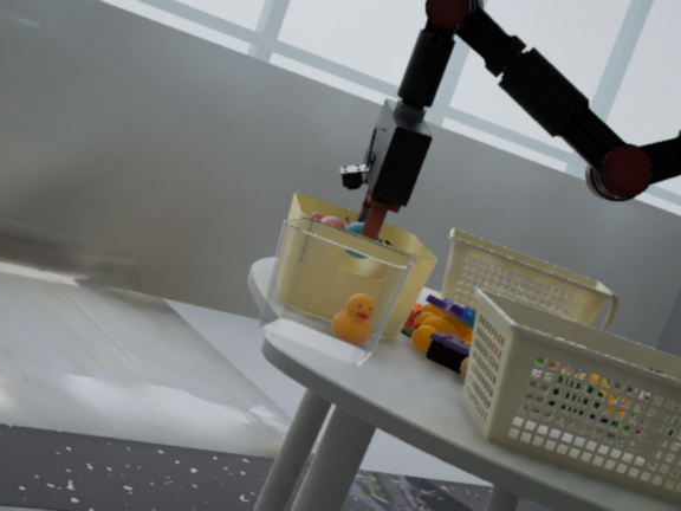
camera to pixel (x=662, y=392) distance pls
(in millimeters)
914 mm
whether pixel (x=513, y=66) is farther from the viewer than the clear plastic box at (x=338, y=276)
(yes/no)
yes
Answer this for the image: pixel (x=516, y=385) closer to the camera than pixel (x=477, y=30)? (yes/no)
yes
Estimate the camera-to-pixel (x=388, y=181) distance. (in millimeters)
1234 mm
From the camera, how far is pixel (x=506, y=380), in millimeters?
905 mm
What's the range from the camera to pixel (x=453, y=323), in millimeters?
1253 mm
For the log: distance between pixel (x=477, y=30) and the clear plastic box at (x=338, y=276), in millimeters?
422 mm
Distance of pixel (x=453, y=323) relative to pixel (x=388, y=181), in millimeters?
181 mm
